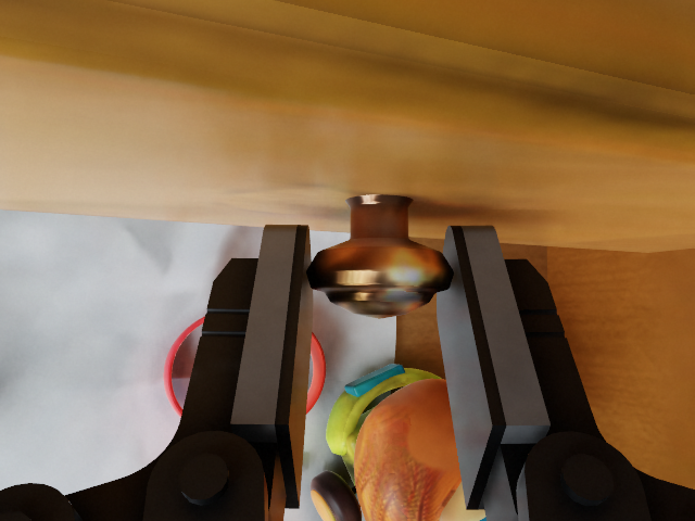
(1) the depth at point <230, 294>?
1) 4 centimeters
2) 9 centimeters
Solution: 2
(2) If I'm looking through this camera, how far away is point <472, 166>?
1) 7 centimeters
2) 4 centimeters
Solution: 1
(3) So how far is point <472, 166> from point <230, 294>?
1) 4 centimeters
2) 7 centimeters
Solution: 1
(4) Assess if point <65, 344> is at a larger distance from the camera than point <353, 431>.
1) No
2) Yes
Solution: 1
